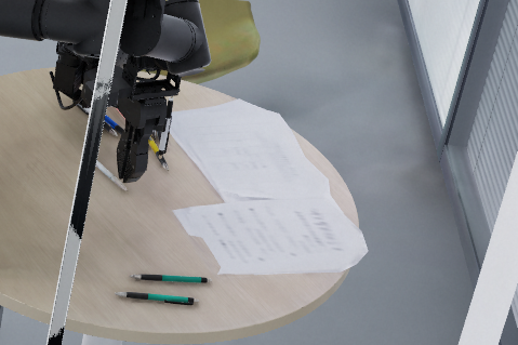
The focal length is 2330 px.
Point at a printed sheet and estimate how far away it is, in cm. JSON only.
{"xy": [284, 223], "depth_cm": 429.1}
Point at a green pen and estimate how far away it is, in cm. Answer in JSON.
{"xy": [185, 301], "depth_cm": 403.4}
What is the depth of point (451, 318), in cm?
546.0
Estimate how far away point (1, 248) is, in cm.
408.7
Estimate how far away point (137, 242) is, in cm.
417.0
